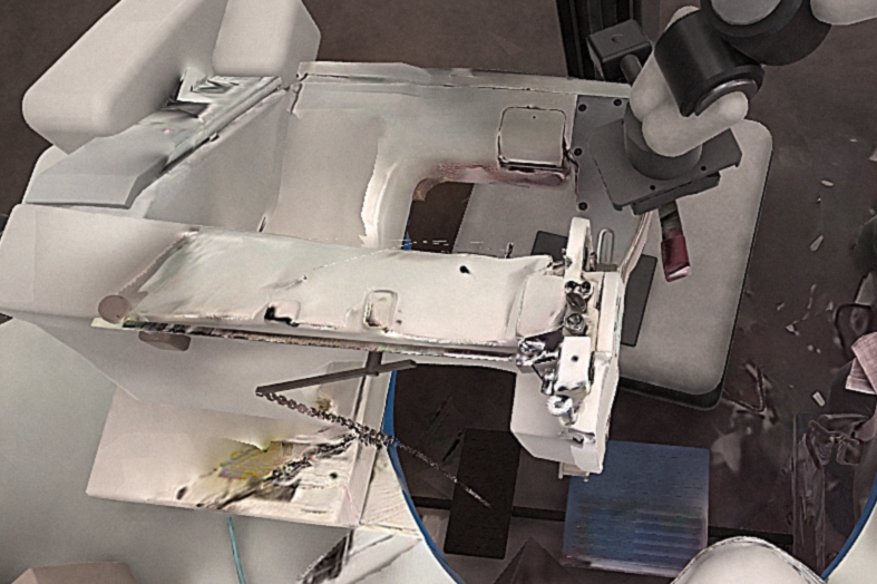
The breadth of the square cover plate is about 6.4 centimeters.
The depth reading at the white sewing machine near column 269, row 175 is 83.3 centimeters.
